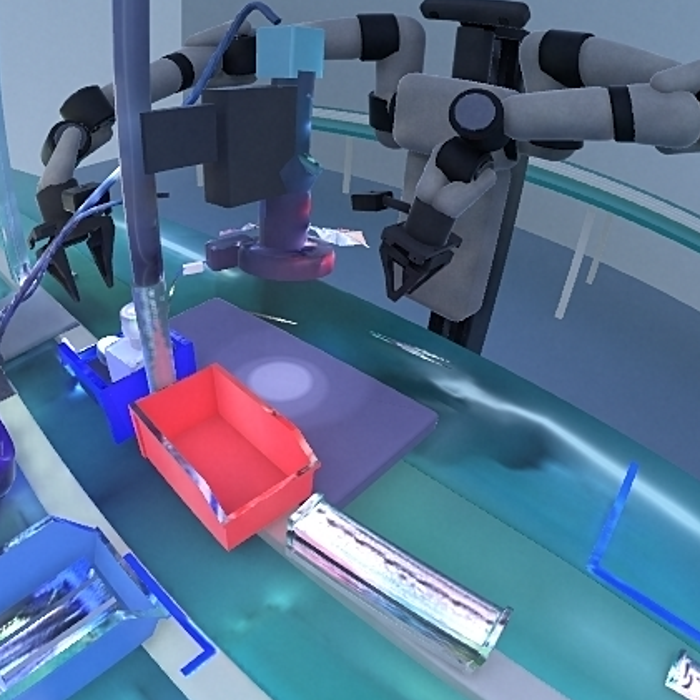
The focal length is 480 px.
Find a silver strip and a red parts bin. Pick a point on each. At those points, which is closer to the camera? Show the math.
Silver strip: at (483, 624), depth ~ 30.6 cm
Red parts bin: at (260, 471), depth ~ 46.9 cm
Depths: 30.6 < 46.9
Closer: silver strip
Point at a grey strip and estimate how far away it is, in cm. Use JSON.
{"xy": [336, 569], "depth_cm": 35.8}
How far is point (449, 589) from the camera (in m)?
0.33
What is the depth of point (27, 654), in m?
0.28
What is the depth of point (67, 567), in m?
0.35
